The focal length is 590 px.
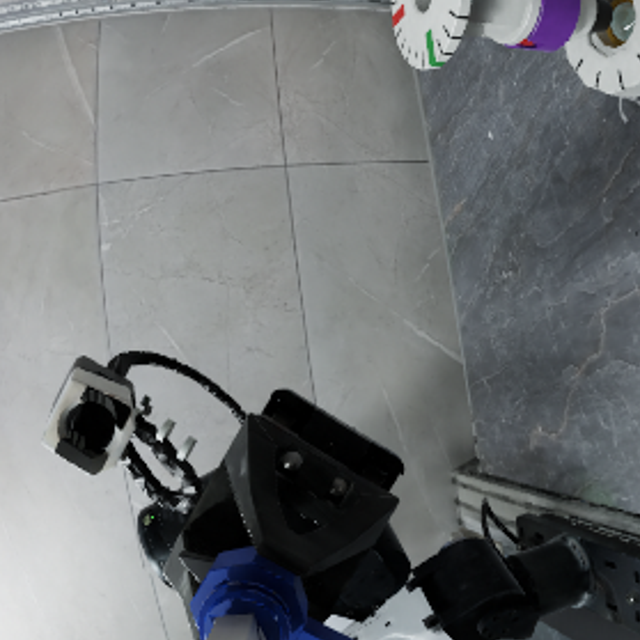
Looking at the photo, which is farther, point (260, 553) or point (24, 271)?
point (24, 271)

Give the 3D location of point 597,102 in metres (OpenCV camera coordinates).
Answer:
(0.215, -0.179, 0.409)

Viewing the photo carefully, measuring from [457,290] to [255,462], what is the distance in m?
0.548

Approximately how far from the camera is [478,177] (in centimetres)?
61.7

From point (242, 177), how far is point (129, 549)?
50.0cm

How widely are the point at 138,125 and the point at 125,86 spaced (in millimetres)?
66

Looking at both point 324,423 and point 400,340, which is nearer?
point 324,423

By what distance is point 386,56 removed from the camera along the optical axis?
82.8 centimetres

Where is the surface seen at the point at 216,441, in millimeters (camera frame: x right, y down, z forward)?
(-132, 150, 718)

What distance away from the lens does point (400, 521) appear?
75.4cm

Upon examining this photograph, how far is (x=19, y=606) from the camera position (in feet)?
2.082

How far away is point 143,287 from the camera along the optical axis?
0.721 m

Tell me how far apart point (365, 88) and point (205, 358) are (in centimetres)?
44.8

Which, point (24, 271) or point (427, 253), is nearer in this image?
point (24, 271)

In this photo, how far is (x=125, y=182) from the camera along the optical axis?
2.394 ft

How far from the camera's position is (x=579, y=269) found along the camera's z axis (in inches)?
18.27

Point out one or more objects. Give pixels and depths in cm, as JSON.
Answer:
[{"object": "white flanged cylinder", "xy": [446, 8], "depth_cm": 15.8}]

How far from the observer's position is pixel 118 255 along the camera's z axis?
2.358 ft
